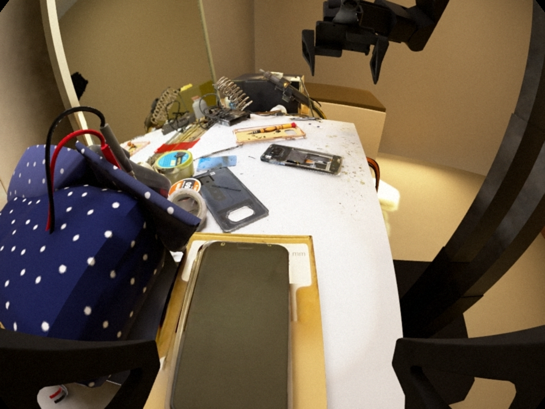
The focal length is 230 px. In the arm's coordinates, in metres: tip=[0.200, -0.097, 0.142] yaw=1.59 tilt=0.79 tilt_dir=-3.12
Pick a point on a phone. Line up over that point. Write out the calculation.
Phone: pixel (213, 348)
Where the gripper would land: (275, 379)
Gap right in the image ≈ -0.040 m
Gap up in the image ≈ 0.020 m
Image right, in the arm's axes = (cos(yaw), sin(yaw)) = (cos(1.59), sin(1.59)) = (-0.019, 1.000)
Image up, in the arm's axes = (-sin(yaw), cos(yaw)) = (-1.000, -0.019)
Move = gap right × image right + gap up × image up = -0.040 × (-0.019, 1.000) + 0.020 × (-1.000, -0.019) = (-0.019, -0.040) m
Goal = tip + move = (0.200, -0.097) + (-0.019, -0.040) = (0.181, -0.137) m
Length of the move = √((-0.019)² + (-0.040)²) = 0.044 m
Lined up to begin with (within 0.02 m)? 0.044 ≥ 0.02, so no
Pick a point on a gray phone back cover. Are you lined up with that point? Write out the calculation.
Gray phone back cover: pixel (218, 209)
Where the gripper would land: (275, 379)
Gap right in the image ≈ -0.086 m
Gap up in the image ≈ 0.249 m
Image right, in the arm's axes = (cos(yaw), sin(yaw)) = (cos(1.59), sin(1.59)) = (-0.019, 1.000)
Image up, in the arm's axes = (-sin(yaw), cos(yaw)) = (-1.000, -0.019)
Move = gap right × image right + gap up × image up = -0.086 × (-0.019, 1.000) + 0.249 × (-1.000, -0.019) = (-0.247, -0.091) m
Goal = tip + move = (0.200, -0.097) + (-0.247, -0.091) = (-0.047, -0.188) m
Length of the move = √((-0.247)² + (-0.091)²) = 0.263 m
Lined up (within 0.02 m)? 0.263 ≥ 0.02, so no
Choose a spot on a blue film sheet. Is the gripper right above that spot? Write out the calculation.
Blue film sheet: pixel (213, 162)
Where the gripper would land: (275, 379)
Gap right in the image ≈ -0.125 m
Gap up in the image ≈ 0.393 m
Image right, in the arm's axes = (cos(yaw), sin(yaw)) = (cos(1.59), sin(1.59)) = (-0.019, 1.000)
Image up, in the arm's axes = (-sin(yaw), cos(yaw)) = (-1.000, -0.019)
Move = gap right × image right + gap up × image up = -0.125 × (-0.019, 1.000) + 0.393 × (-1.000, -0.019) = (-0.391, -0.132) m
Goal = tip + move = (0.200, -0.097) + (-0.391, -0.132) = (-0.191, -0.229) m
Length of the move = √((-0.391)² + (-0.132)²) = 0.413 m
Lined up (within 0.02 m)? 0.413 ≥ 0.02, so no
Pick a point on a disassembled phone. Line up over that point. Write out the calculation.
Disassembled phone: pixel (314, 162)
Where the gripper would land: (275, 379)
Gap right in the image ≈ 0.084 m
Gap up in the image ≈ 0.389 m
Image right, in the arm's axes = (cos(yaw), sin(yaw)) = (cos(1.59), sin(1.59)) = (-0.019, 1.000)
Image up, in the arm's axes = (-sin(yaw), cos(yaw)) = (-1.000, -0.019)
Move = gap right × image right + gap up × image up = 0.084 × (-0.019, 1.000) + 0.389 × (-1.000, -0.019) = (-0.391, 0.077) m
Goal = tip + move = (0.200, -0.097) + (-0.391, 0.077) = (-0.191, -0.020) m
Length of the move = √((-0.391)² + 0.077²) = 0.399 m
Lined up to begin with (within 0.02 m)? 0.399 ≥ 0.02, so no
